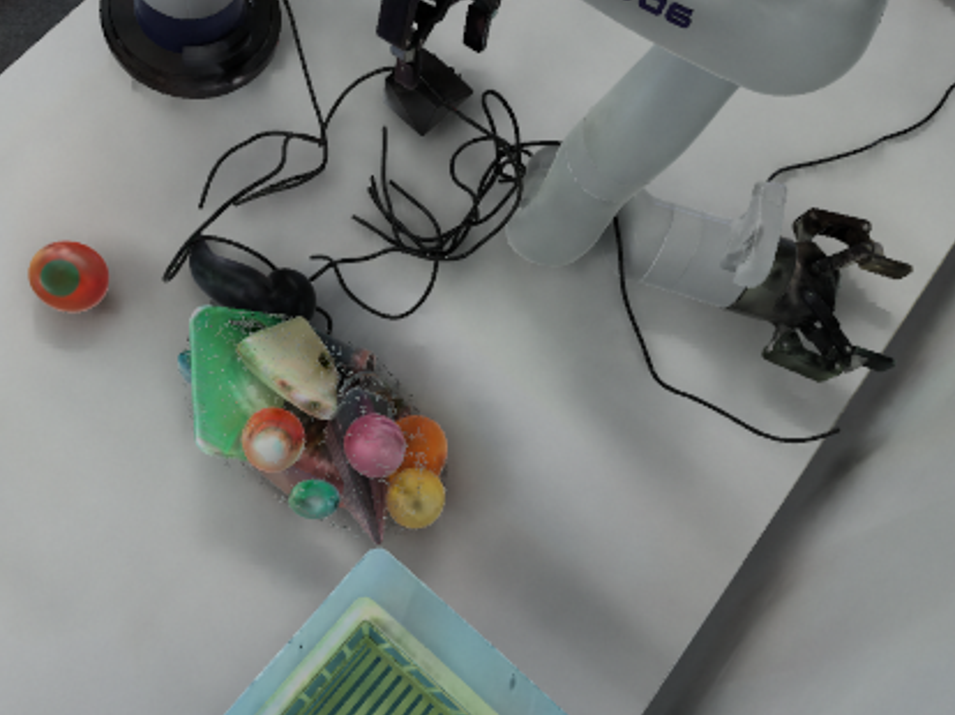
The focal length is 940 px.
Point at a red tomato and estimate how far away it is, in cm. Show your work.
Position in the image: (74, 273)
Opposite edges: (27, 276), (108, 276)
Apparent span = 108 - 27 = 81 px
Actual span ≈ 6.1 cm
Depth = focal length · actual span / apparent span = 940 · 6.1 / 81 = 70.8 cm
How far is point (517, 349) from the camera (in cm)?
81.3
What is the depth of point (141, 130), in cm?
82.4
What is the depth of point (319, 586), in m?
0.743
